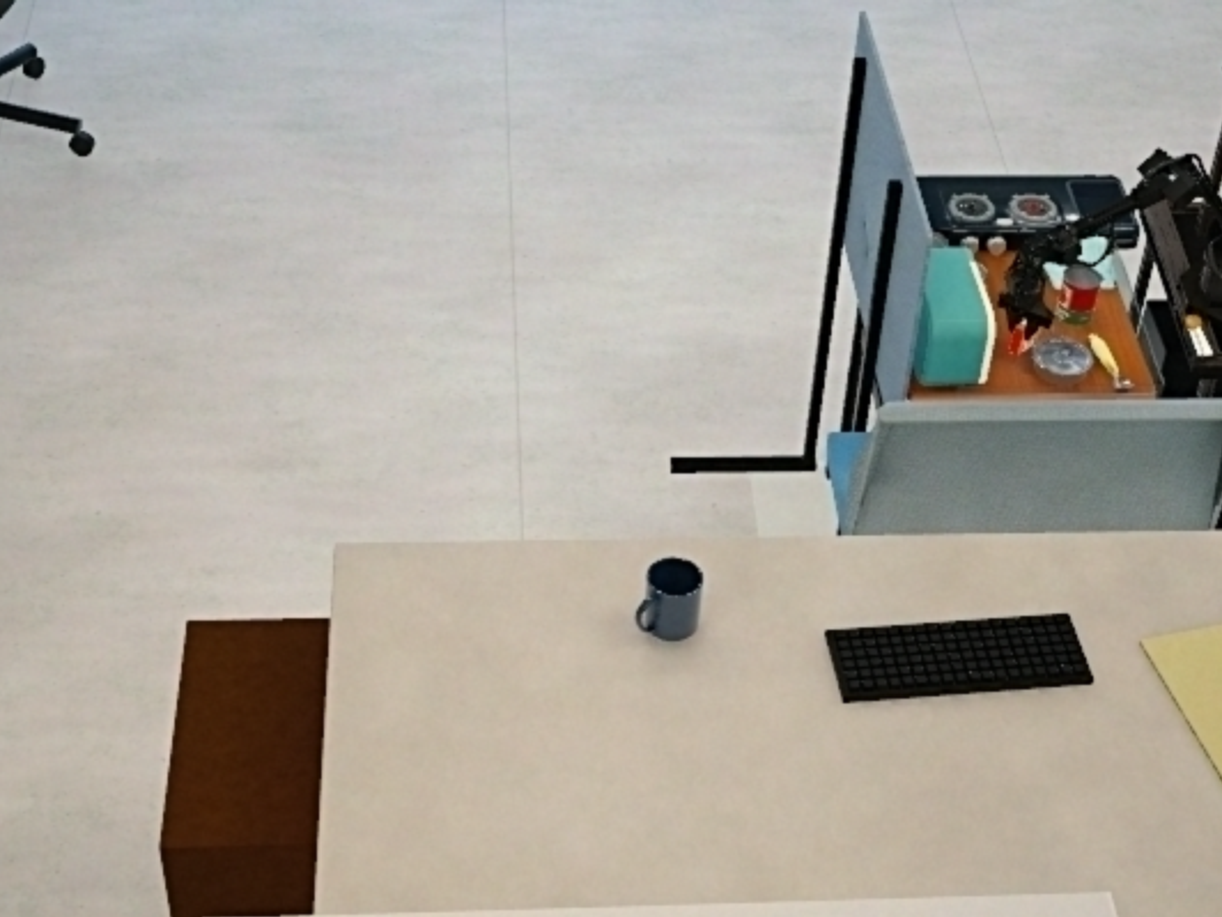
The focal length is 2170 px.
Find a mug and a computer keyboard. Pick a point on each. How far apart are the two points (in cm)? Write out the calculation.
Mug: pixel (669, 589), depth ≈ 309.0 cm
Computer keyboard: pixel (940, 669), depth ≈ 302.5 cm
Gap in the image plane ≈ 39.3 cm
Depth gap = 309.0 - 302.5 = 6.5 cm
Straight-line distance = sqrt(gap in the image plane^2 + depth gap^2) = sqrt(39.3^2 + 6.5^2) = 39.8 cm
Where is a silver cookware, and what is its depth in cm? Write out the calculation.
Pixel: (1060, 361)
Opposite edges: (1034, 350), (1093, 362)
Size in the image = sqrt((1093 - 1034)^2 + (362 - 350)^2) = 60 px
Actual size ≈ 9.8 cm
Distance = focal length * actual size / size in the image = 2170 * 9.8 / 60 = 354.4 cm
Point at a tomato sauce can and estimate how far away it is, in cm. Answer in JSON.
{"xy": [1085, 281], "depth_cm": 367.0}
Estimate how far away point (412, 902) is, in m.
2.71
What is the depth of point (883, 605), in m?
3.14
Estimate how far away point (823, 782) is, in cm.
288.7
